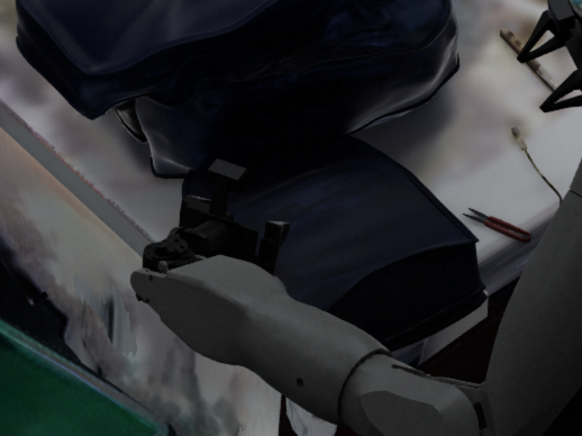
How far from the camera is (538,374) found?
1778mm

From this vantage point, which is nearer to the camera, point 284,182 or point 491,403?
point 491,403

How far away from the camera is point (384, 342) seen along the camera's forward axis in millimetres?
2357

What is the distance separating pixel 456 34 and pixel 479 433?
963 millimetres

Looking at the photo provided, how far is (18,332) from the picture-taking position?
9.628 ft

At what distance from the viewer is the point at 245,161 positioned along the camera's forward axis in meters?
2.543

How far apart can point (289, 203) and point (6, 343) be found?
2.329ft

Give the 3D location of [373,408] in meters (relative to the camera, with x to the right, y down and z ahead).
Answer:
(0.085, 0.195, 1.856)

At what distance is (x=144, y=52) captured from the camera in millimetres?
2428

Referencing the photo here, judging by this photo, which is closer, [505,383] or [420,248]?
[505,383]

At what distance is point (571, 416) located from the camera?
2.991 m

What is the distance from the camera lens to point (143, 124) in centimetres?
258.1

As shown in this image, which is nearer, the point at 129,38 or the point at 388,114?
the point at 129,38

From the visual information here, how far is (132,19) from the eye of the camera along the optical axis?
248.8 centimetres

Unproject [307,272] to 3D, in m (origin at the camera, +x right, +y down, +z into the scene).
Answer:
(0.021, 0.071, 2.363)

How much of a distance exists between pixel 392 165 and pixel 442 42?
0.192 metres

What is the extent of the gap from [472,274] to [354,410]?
0.550m
